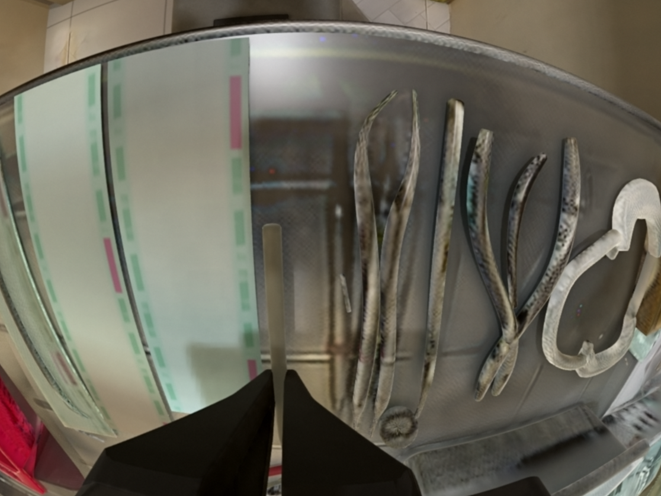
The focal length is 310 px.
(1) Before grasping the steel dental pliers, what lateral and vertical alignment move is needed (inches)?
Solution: Right: 3.8 inches, up: 0.1 inches
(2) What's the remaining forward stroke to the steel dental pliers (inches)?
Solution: About 0.2 inches
